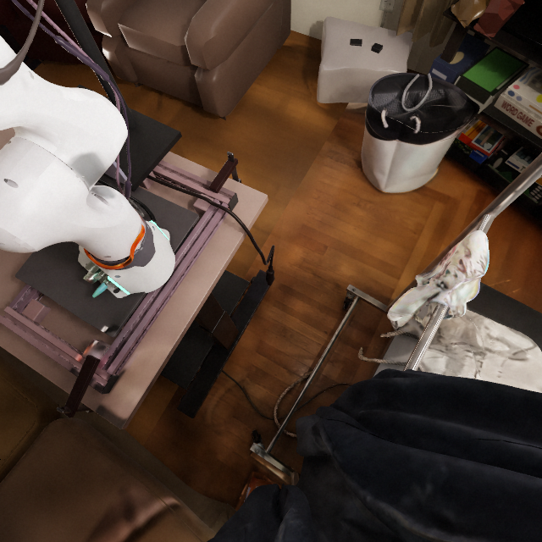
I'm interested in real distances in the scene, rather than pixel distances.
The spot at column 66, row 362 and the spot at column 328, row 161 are 59.4 in apart.
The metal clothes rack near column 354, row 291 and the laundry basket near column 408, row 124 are 27.2 in apart.
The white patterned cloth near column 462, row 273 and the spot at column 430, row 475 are 17.4 in apart.
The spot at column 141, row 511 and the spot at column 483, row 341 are 40.2 in apart.
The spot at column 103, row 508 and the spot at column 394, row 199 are 64.0 in apart.
